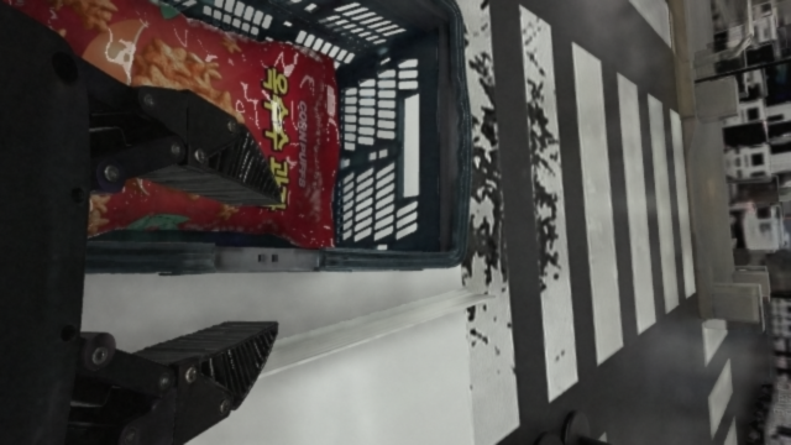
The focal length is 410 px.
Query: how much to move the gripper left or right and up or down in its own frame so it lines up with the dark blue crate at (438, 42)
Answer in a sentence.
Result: The gripper should go 84 millimeters to the right and 174 millimeters up.
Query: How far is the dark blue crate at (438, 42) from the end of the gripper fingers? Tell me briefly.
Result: 228 millimeters in a straight line.
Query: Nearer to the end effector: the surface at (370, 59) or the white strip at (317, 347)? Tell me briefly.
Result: Nearer: the white strip at (317, 347)
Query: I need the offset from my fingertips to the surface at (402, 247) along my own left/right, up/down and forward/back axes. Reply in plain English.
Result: 53 millimeters to the right, 12 millimeters up and 140 millimeters forward in the hand's frame.
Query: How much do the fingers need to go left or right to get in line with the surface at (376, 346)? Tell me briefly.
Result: My estimate is 10 millimeters to the right.
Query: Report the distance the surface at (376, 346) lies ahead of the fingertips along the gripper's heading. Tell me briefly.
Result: 260 millimeters or so.
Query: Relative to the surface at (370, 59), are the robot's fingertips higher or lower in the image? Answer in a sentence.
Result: The robot's fingertips are lower in the image.
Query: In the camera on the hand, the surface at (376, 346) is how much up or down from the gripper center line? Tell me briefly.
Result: 91 millimeters down in the wrist view.
